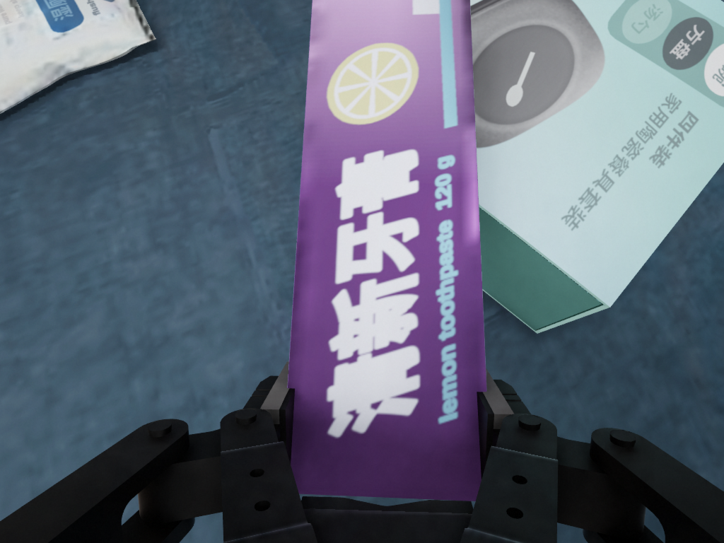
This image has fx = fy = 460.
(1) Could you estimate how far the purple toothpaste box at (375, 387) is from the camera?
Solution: Approximately 128 mm
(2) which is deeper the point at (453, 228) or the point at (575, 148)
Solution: The point at (575, 148)
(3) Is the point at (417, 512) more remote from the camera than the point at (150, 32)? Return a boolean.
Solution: False
